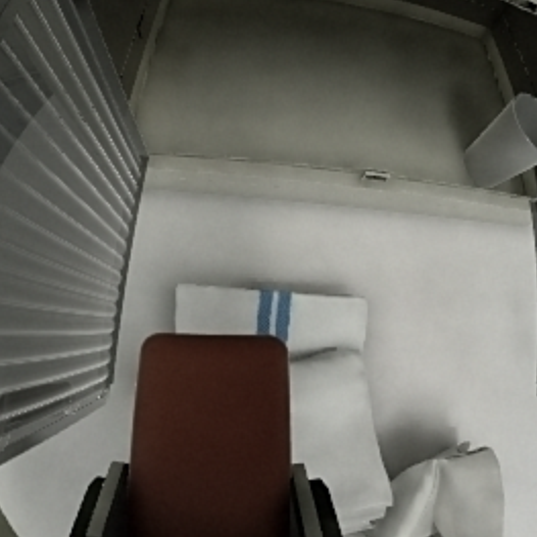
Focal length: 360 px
Q: how far are the fingertips from the cup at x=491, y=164? Report lengths in centimeters.
Approx. 35.2 centimeters.
